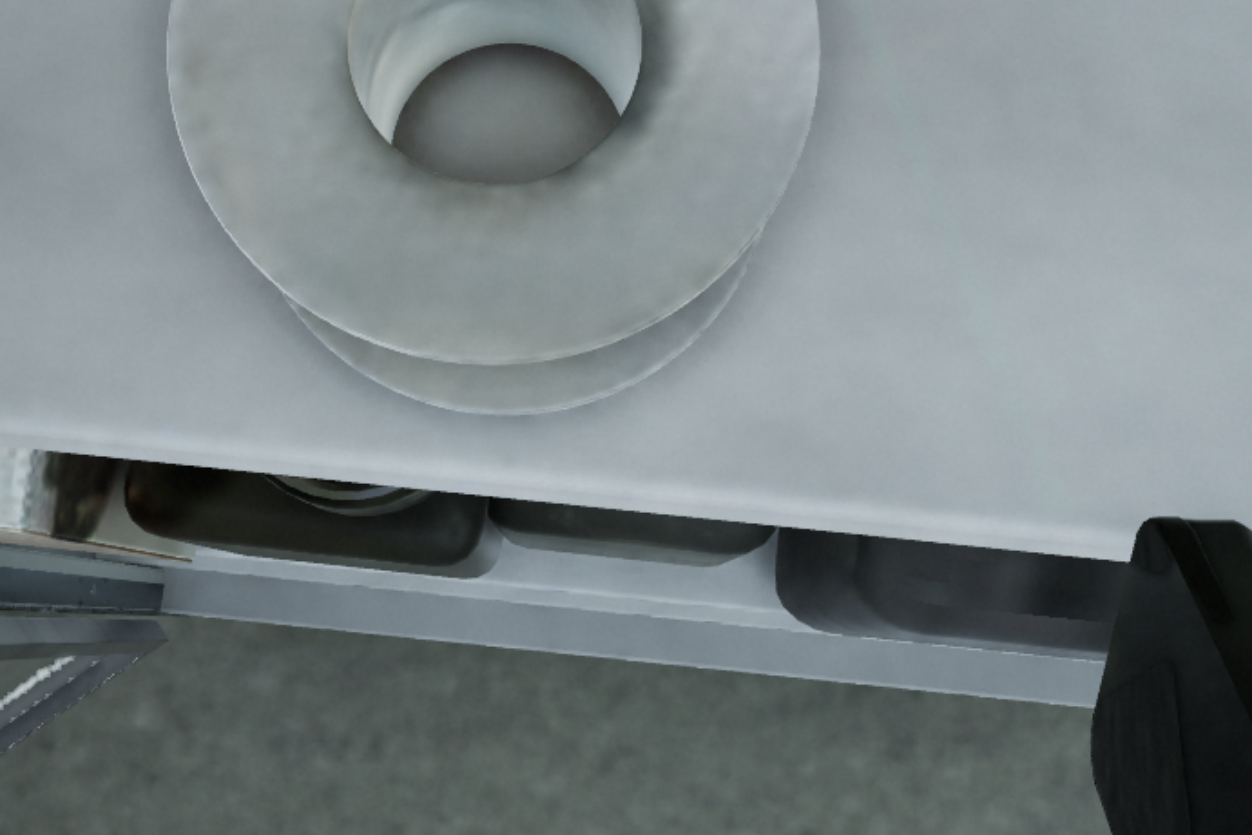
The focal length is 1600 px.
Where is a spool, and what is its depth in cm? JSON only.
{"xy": [294, 131], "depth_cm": 12.4}
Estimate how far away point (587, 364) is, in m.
0.15
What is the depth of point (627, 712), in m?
1.18
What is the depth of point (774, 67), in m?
0.12
